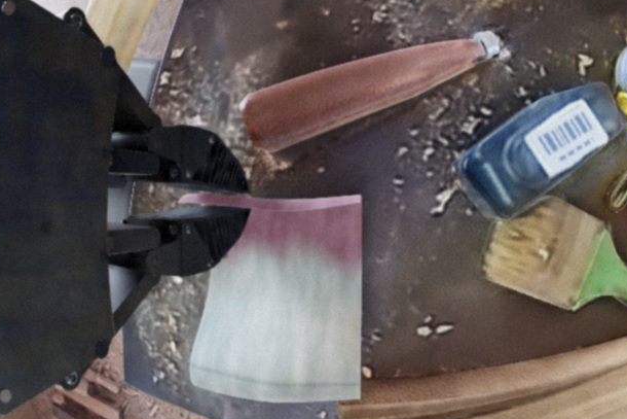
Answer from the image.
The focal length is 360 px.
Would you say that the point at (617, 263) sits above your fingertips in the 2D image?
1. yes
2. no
2.
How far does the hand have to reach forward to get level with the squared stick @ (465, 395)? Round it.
0.01 m
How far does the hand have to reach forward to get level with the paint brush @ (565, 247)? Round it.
0.04 m
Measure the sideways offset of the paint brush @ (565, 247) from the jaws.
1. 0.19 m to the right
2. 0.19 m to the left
1.
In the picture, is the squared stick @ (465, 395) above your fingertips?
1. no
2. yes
1.
